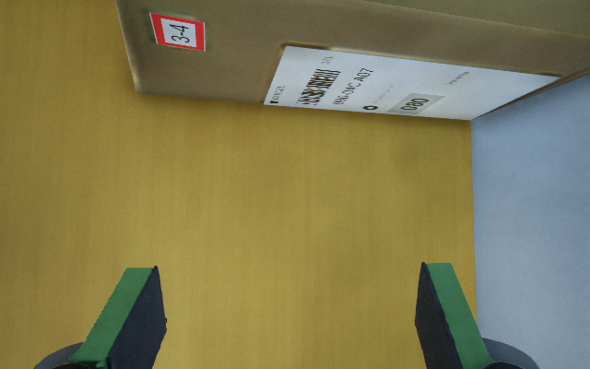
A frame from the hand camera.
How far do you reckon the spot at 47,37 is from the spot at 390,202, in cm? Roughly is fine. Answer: 21 centimeters
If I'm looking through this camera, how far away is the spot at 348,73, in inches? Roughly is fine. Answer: 8 inches
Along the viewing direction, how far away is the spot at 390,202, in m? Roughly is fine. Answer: 0.27 meters
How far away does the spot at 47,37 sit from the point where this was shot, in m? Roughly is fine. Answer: 0.24 meters
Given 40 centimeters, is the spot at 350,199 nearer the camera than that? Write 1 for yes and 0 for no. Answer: 1
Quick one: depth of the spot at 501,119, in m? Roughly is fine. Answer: 0.27 meters
